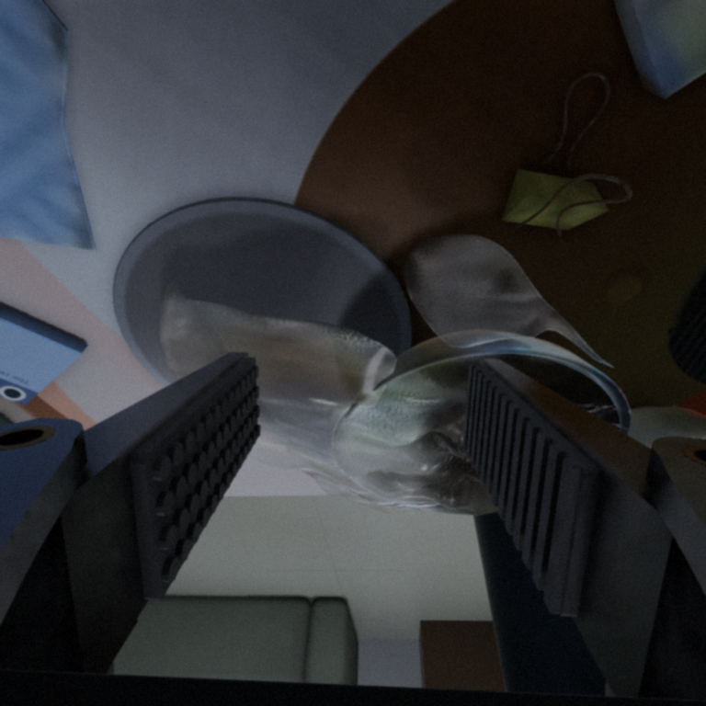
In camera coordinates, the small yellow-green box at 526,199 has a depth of 19.2 centimetres.
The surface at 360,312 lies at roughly 25.8 centimetres from the camera.
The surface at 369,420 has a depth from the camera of 23.6 centimetres.
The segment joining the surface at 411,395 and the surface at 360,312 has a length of 6.6 centimetres.
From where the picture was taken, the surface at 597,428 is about 6.1 centimetres away.
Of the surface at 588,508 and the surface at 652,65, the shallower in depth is the surface at 588,508.
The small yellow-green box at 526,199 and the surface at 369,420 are 13.7 centimetres apart.
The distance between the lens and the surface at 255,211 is 21.6 centimetres.
